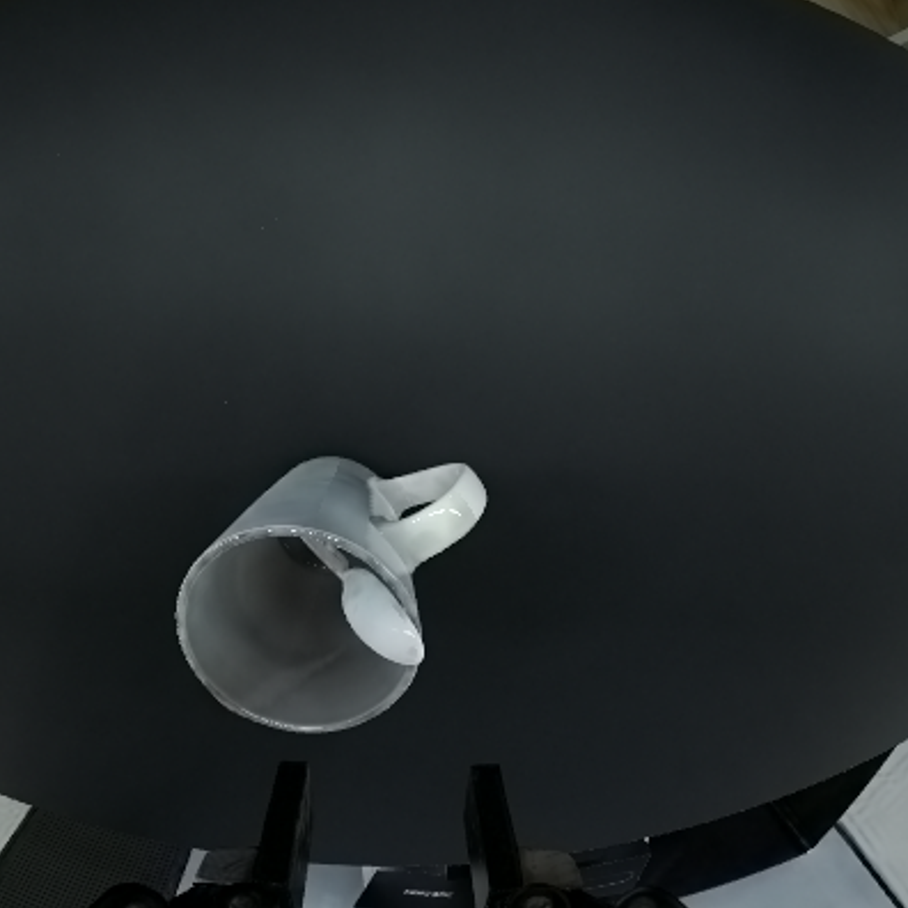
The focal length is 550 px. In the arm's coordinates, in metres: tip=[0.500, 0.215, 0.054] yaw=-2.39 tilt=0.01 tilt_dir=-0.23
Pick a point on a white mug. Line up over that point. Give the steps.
White mug: pixel (262, 606)
Where the gripper would land: (388, 656)
Gap right in the image ≈ -0.059 m
Gap up in the image ≈ -0.018 m (measured parallel to the ground, though from here the point appears above the landing spot)
Image right, in the arm's axes = (cos(yaw), sin(yaw)) = (cos(-2.39), sin(-2.39)) = (-0.731, -0.683)
Image up, in the arm's axes = (-sin(yaw), cos(yaw)) = (0.683, -0.731)
Move = gap right * image right + gap up * image up = -0.059 * (-0.731, -0.683) + (-0.018) * (0.683, -0.731) = (0.031, 0.053) m
New position = tip + move = (0.500, 0.215) + (0.031, 0.053) = (0.531, 0.268) m
Length of the move = sqrt(0.031^2 + 0.053^2) = 0.061 m
Lined up before moving (within 0.02 m)? 0.061 >= 0.02, so no
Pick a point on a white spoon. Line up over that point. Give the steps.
White spoon: pixel (402, 643)
Where the gripper would land: (388, 656)
Gap right in the image ≈ 0.004 m
Gap up in the image ≈ 0.010 m
Image right, in the arm's axes = (cos(yaw), sin(yaw)) = (cos(-2.39), sin(-2.39)) = (-0.731, -0.683)
Image up, in the arm's axes = (-sin(yaw), cos(yaw)) = (0.683, -0.731)
Move = gap right * image right + gap up * image up = 0.004 * (-0.731, -0.683) + 0.010 * (0.683, -0.731) = (0.004, -0.010) m
New position = tip + move = (0.500, 0.215) + (0.004, -0.010) = (0.504, 0.205) m
Length of the move = sqrt(0.004^2 + (-0.010)^2) = 0.011 m
Lined up before moving (within 0.02 m)? 0.011 < 0.02, so yes
